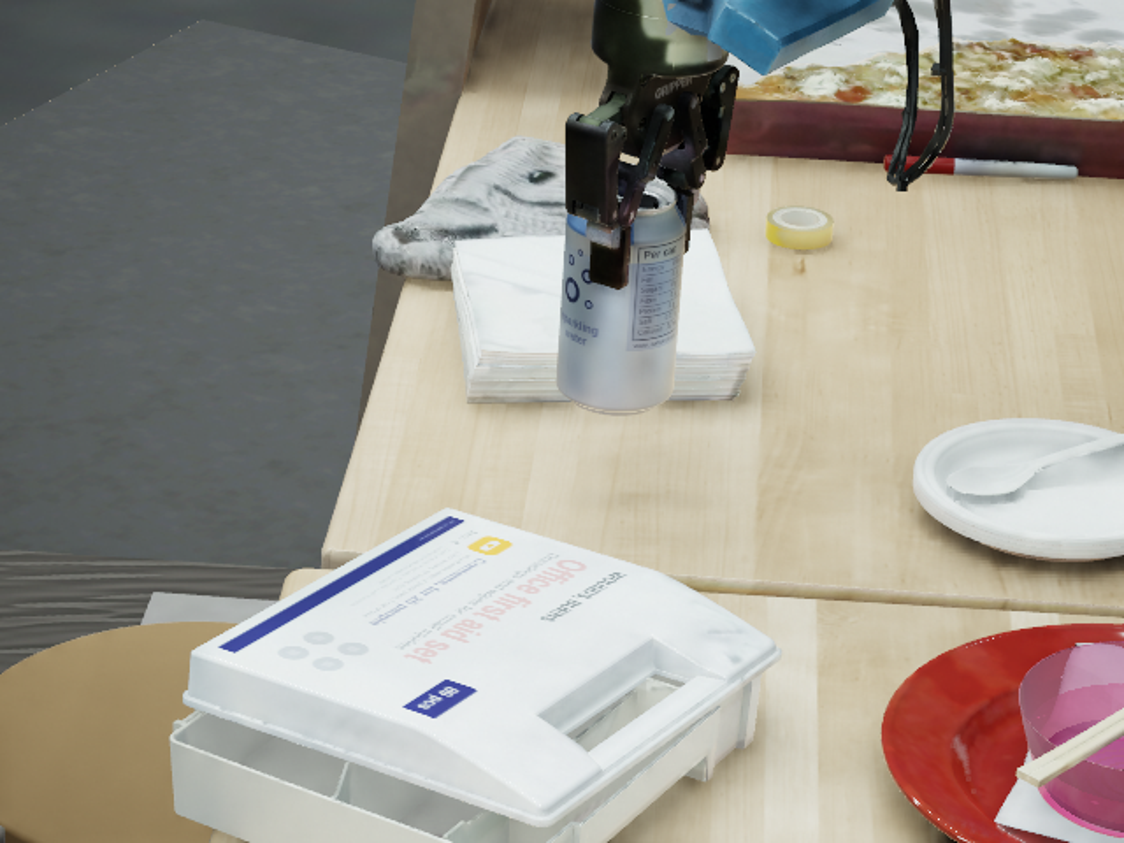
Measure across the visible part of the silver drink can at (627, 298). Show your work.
True size ≈ 6.4 cm
Edge pixels: (562, 293), (679, 302)
Apparent size = √((679 − 562)² + (302 − 293)²) = 117 px
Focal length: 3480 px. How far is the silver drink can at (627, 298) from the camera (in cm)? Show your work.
Distance from the camera = focal length × true size / apparent size = 3480 × 6.4 / 117 = 190.4 cm
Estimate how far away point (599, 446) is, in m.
2.04
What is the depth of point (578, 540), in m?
1.94
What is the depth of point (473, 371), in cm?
207.4
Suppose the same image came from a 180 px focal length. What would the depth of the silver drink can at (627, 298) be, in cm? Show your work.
Distance from the camera = focal length × true size / apparent size = 180 × 6.4 / 117 = 9.8 cm
